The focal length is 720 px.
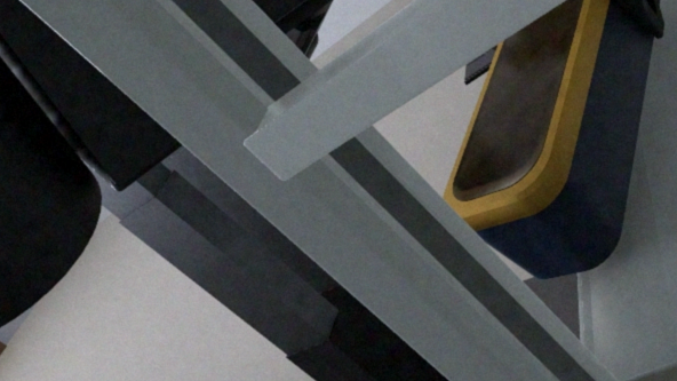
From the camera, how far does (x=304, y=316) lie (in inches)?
33.56

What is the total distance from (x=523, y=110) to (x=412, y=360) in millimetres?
701

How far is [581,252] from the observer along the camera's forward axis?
34.8cm

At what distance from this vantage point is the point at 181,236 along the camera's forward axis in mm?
805

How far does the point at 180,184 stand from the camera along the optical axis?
801 mm

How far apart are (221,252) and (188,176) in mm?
124

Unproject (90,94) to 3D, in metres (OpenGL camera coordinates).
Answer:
(-0.089, 0.035, -0.266)

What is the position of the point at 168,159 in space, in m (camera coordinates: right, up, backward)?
(-0.200, 0.037, -0.870)

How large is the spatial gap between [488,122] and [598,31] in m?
0.080

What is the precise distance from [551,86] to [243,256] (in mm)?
526

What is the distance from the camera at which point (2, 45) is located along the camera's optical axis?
0.257 meters

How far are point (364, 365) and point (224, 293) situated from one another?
7.56 inches

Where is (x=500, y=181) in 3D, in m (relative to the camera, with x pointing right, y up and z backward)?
(0.078, 0.004, -0.341)

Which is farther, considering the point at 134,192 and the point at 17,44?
the point at 134,192

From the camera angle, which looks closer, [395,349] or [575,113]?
[575,113]

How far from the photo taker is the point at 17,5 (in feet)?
0.783

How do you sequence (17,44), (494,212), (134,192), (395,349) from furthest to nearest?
(395,349) → (134,192) → (494,212) → (17,44)

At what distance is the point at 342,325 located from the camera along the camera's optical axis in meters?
0.886

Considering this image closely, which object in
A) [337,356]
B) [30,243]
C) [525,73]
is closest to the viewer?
[30,243]

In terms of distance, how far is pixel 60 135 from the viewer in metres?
0.297

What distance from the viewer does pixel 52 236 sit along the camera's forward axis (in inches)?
10.89

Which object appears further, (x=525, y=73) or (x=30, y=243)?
(x=525, y=73)

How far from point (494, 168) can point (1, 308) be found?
0.221 m
